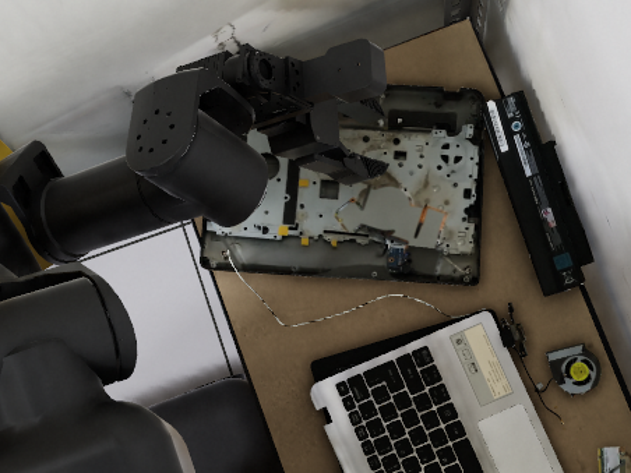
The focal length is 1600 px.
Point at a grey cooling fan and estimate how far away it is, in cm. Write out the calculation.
Position in the image: (580, 374)
Endpoints: (550, 367), (601, 371)
Apparent span = √((601 − 550)² + (371 − 367)²) = 51 px
Physical span ≈ 5.0 cm
Depth = focal length × physical span / apparent span = 1600 × 5.0 / 51 = 156.9 cm
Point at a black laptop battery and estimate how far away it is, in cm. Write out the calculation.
Position in the image: (546, 187)
Endpoints: (507, 95), (571, 288)
Apparent span = √((571 − 507)² + (288 − 95)²) = 203 px
Physical span ≈ 20.8 cm
Depth = focal length × physical span / apparent span = 1600 × 20.8 / 203 = 163.9 cm
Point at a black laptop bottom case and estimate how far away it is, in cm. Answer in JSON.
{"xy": [464, 106], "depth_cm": 168.3}
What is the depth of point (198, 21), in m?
1.585
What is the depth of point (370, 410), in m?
1.615
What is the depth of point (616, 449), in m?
1.581
